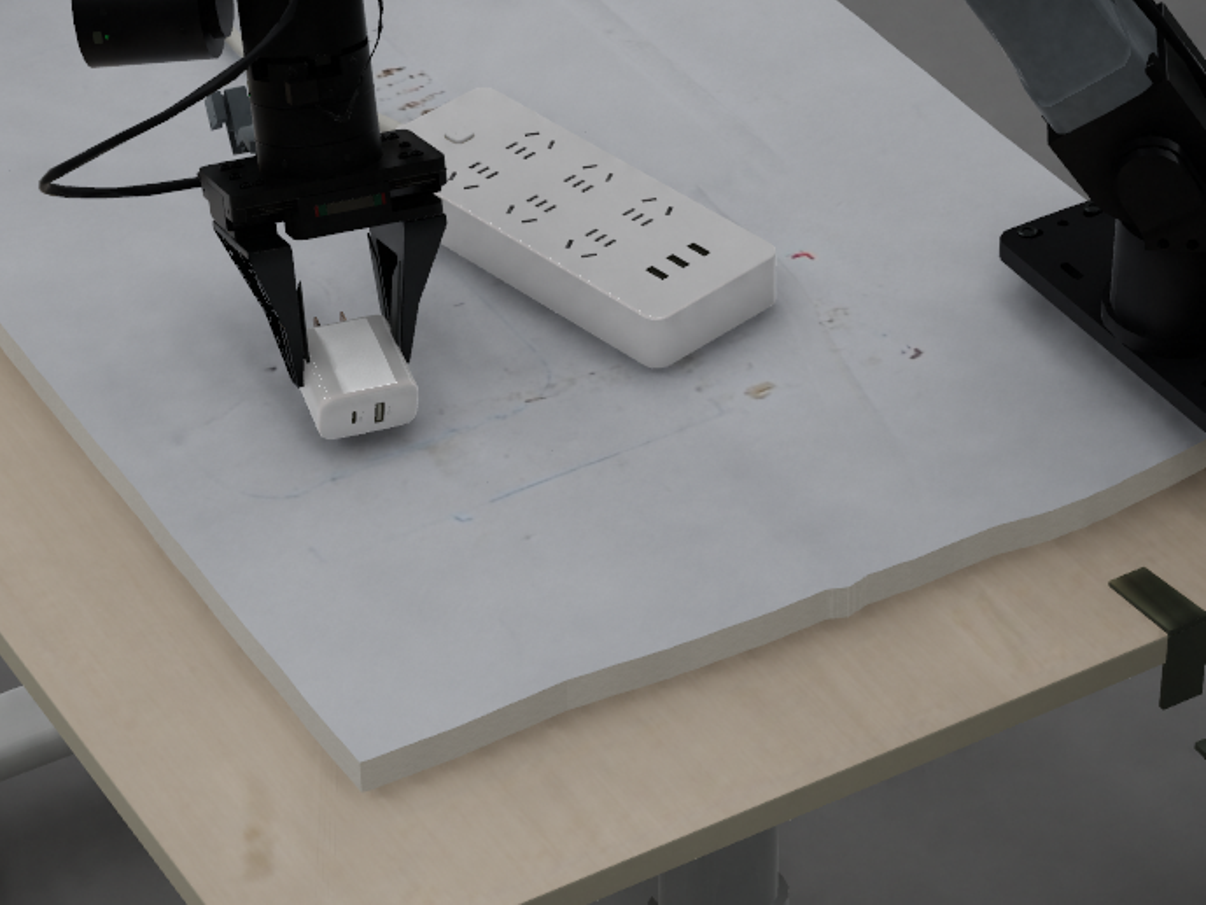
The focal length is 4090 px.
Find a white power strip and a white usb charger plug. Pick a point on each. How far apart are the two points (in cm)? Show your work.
White power strip: at (678, 273), depth ~ 194.2 cm
White usb charger plug: at (363, 385), depth ~ 187.0 cm
Difference in the image plane ~ 15.6 cm
Depth difference = 194.2 - 187.0 = 7.2 cm
Straight-line distance = sqrt(difference in the image plane**2 + depth difference**2) = sqrt(15.6**2 + 7.2**2) = 17.2 cm
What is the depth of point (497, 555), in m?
1.822
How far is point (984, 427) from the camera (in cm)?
188.9
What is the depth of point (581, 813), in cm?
171.0
